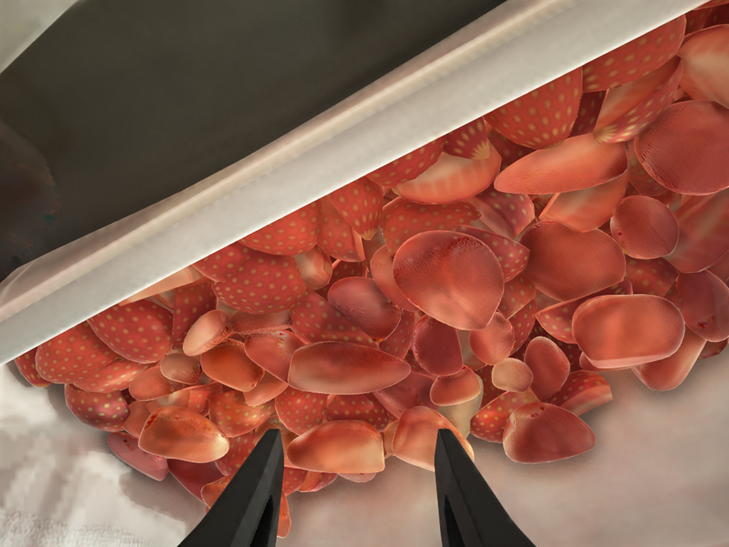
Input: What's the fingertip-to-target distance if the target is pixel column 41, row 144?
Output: 16.6cm
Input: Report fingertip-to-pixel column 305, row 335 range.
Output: 4.1cm
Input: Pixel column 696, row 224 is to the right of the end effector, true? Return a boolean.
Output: True
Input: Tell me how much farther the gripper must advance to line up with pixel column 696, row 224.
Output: 4.4cm
